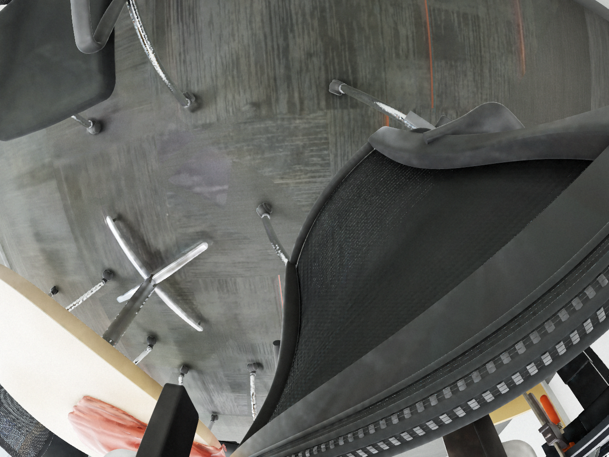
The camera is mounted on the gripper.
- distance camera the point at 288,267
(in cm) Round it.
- 57 cm
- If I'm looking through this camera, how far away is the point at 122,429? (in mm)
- 383 mm
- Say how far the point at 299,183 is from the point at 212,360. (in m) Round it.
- 1.04 m
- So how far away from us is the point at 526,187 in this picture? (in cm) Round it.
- 11 cm
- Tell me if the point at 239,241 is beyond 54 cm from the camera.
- yes
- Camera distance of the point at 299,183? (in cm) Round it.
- 98 cm
